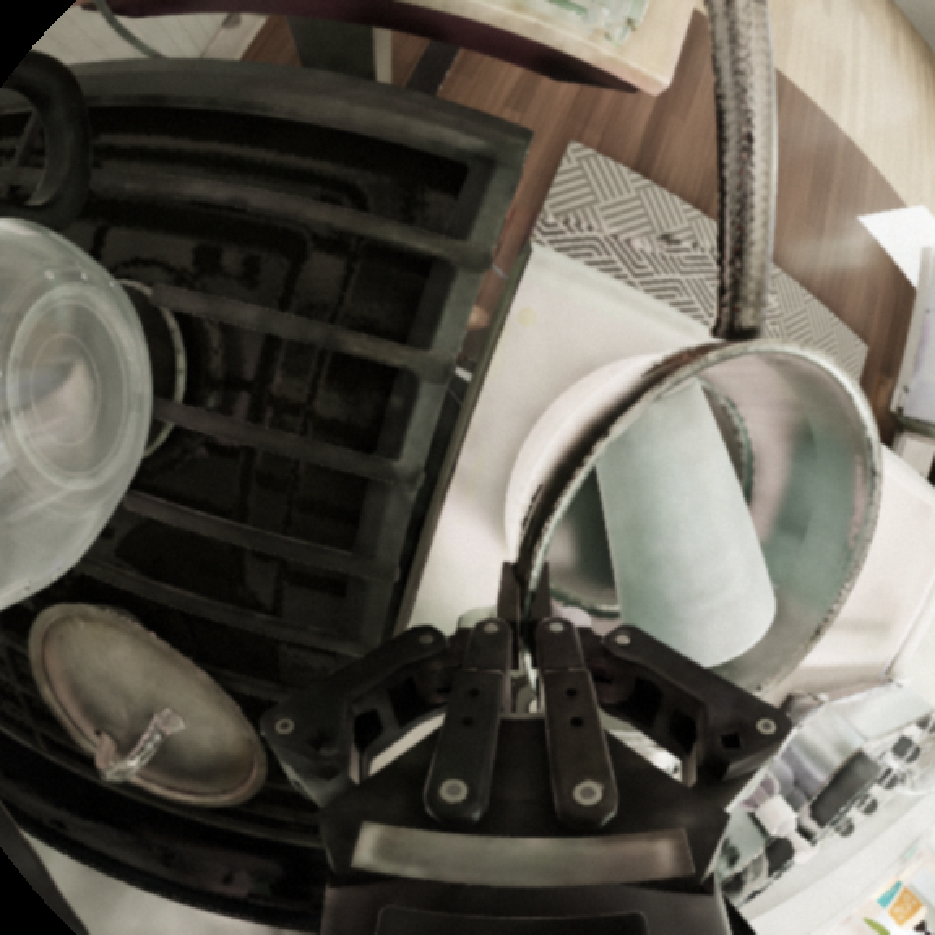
Query: Looking at this frame, how far are the fingertips from the dish rack at (810, 765)? Tell me briefly.
Result: Roughly 394 mm.
Query: Can you tell me the distance from the gripper's fingers to the stove grate at (401, 471)? Tell me briefly.
Result: It measures 75 mm.
